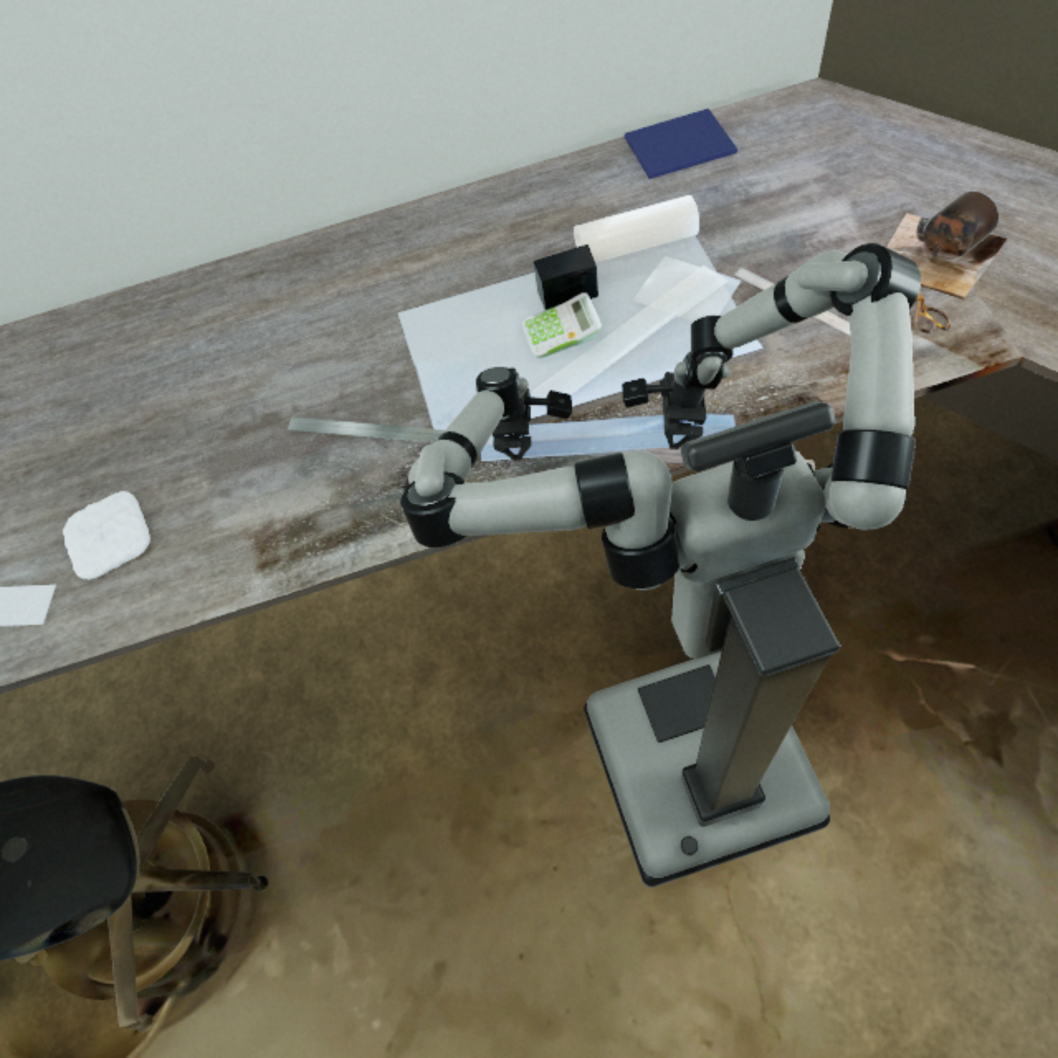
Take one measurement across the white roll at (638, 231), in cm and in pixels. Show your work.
Physical size ~ 8.4 cm
Edge pixels: (632, 210), (643, 249)
Size in pixels = sqrt((643 - 632)**2 + (249 - 210)**2) = 41 px
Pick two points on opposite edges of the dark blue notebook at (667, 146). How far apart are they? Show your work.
Physical size ~ 22.2 cm
Edge pixels: (635, 156), (723, 130)
Size in pixels = sqrt((723 - 635)**2 + (156 - 130)**2) = 92 px
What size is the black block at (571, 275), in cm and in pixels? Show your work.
Physical size ~ 12.5 cm
Edge pixels: (537, 284), (596, 269)
Size in pixels = sqrt((596 - 537)**2 + (284 - 269)**2) = 61 px
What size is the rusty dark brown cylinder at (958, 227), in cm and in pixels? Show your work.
Physical size ~ 15.3 cm
Edge pixels: (929, 251), (993, 200)
Size in pixels = sqrt((993 - 929)**2 + (251 - 200)**2) = 82 px
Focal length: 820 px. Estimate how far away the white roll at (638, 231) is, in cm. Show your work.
Depth = focal length * physical size / size in pixels = 820 * 8.4 / 41 = 168.0 cm
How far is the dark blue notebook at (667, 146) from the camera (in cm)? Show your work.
Depth = focal length * physical size / size in pixels = 820 * 22.2 / 92 = 197.9 cm
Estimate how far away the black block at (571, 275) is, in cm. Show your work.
Depth = focal length * physical size / size in pixels = 820 * 12.5 / 61 = 168.0 cm
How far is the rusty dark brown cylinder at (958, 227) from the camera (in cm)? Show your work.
Depth = focal length * physical size / size in pixels = 820 * 15.3 / 82 = 153.0 cm
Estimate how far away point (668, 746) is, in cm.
203.4
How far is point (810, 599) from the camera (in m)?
1.09
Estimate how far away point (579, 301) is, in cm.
169.2
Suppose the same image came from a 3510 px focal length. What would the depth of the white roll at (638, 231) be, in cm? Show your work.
Depth = focal length * physical size / size in pixels = 3510 * 8.4 / 41 = 719.1 cm
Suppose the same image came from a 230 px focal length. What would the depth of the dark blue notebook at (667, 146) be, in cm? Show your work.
Depth = focal length * physical size / size in pixels = 230 * 22.2 / 92 = 55.5 cm
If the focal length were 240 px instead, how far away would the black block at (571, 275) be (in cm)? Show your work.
Depth = focal length * physical size / size in pixels = 240 * 12.5 / 61 = 49.2 cm
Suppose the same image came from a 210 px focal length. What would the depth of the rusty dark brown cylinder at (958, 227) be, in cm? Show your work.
Depth = focal length * physical size / size in pixels = 210 * 15.3 / 82 = 39.2 cm
